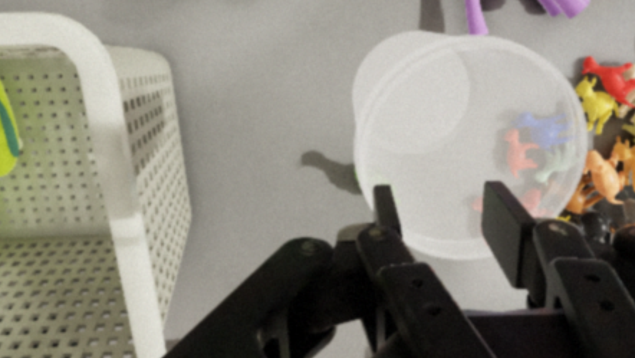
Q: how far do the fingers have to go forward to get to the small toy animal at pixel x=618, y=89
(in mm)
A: 140 mm forward.
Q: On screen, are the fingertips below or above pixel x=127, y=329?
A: In the image, the fingertips are above pixel x=127, y=329.
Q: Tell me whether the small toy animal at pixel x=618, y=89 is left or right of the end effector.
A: For the small toy animal at pixel x=618, y=89, it's right.
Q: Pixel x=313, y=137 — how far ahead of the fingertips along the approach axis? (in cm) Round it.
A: About 15 cm, forward only.
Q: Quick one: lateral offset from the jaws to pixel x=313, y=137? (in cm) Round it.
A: About 6 cm to the left.
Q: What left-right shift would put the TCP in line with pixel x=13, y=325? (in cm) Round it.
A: I'd say 22 cm to the left.
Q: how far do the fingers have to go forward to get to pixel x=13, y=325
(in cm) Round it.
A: Looks like 5 cm.
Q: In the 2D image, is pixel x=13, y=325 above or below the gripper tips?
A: Pixel x=13, y=325 appears below the gripper tips in the 2D image.
